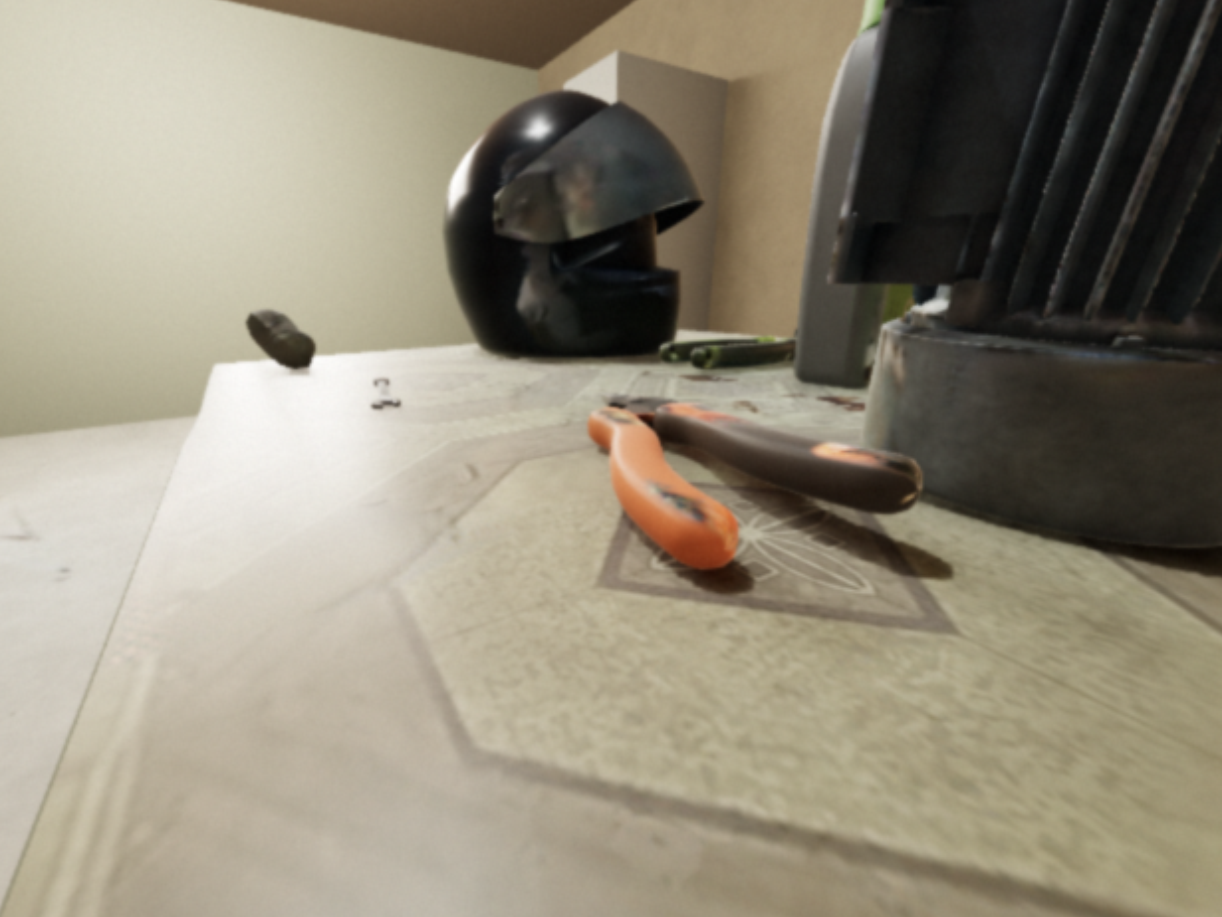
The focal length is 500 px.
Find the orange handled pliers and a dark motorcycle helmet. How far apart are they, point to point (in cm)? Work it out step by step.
Orange handled pliers: pixel (810, 461), depth ≈ 15.0 cm
Dark motorcycle helmet: pixel (604, 189), depth ≈ 48.1 cm
Gap across the image ≈ 27.2 cm
Depth gap = 48.1 − 15.0 = 33.1 cm
Straight-line distance = √(gap across the image² + depth gap²) = √(27.2² + 33.1²) = 42.8 cm
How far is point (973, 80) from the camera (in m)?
0.150
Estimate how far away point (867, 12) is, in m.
0.315
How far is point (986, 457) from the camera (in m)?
0.158
